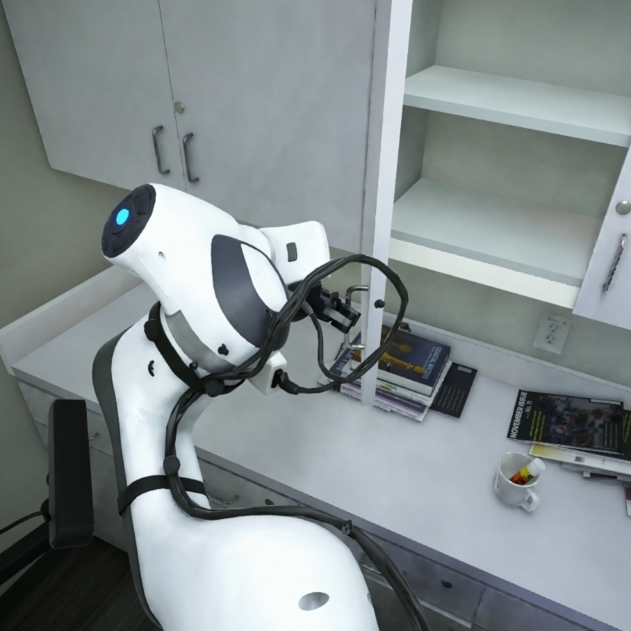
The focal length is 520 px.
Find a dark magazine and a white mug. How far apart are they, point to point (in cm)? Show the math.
Dark magazine: at (536, 417), depth ≈ 140.3 cm
White mug: at (502, 490), depth ≈ 117.2 cm
Difference in the image plane ≈ 18.0 cm
Depth difference = 140.3 - 117.2 = 23.1 cm
Straight-line distance = √(difference in the image plane² + depth difference²) = √(18.0² + 23.1²) = 29.3 cm
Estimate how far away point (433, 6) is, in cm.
107.1
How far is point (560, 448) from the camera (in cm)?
131.0
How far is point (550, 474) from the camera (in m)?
1.272
